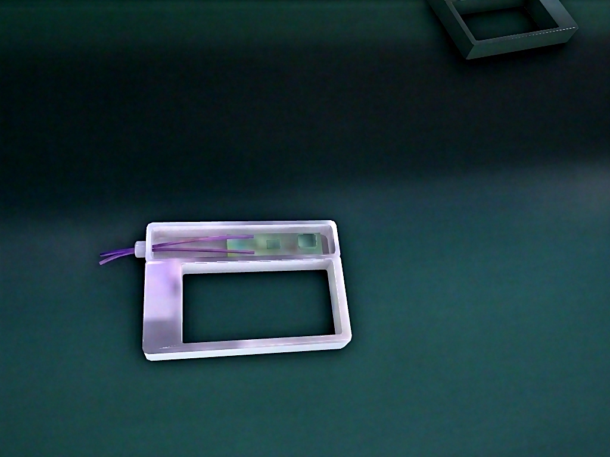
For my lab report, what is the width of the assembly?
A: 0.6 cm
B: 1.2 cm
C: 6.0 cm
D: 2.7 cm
C
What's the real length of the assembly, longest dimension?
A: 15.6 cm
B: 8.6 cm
B
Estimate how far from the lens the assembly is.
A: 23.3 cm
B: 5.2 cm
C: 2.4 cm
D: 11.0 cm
A
